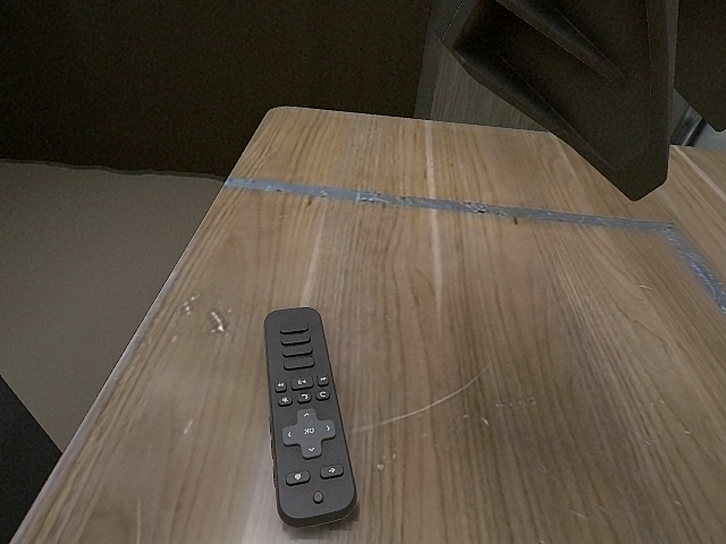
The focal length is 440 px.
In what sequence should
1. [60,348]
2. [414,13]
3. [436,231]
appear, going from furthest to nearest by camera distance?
[414,13], [60,348], [436,231]

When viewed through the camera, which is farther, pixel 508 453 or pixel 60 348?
pixel 60 348

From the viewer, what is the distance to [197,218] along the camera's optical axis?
1867mm

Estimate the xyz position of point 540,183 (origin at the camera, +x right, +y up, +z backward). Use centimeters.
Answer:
(20.6, 10.3, -51.4)

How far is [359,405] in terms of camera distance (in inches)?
11.06

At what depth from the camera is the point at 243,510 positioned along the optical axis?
23.0 centimetres

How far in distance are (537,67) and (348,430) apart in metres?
0.214

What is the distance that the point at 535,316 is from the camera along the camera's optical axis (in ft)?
1.151

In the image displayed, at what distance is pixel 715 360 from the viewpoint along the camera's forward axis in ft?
1.080

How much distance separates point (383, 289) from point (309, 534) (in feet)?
0.613

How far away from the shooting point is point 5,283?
151.1cm

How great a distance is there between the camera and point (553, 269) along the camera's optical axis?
39.7cm

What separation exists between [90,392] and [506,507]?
51.57 inches

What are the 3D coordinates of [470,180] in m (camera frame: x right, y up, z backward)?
(0.122, 0.104, -0.506)

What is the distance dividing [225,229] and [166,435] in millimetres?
201

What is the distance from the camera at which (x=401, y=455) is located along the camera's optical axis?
25.8cm

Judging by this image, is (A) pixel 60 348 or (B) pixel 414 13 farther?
(B) pixel 414 13

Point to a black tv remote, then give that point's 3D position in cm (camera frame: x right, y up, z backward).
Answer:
(302, 358), at (-3.8, -5.5, -27.9)
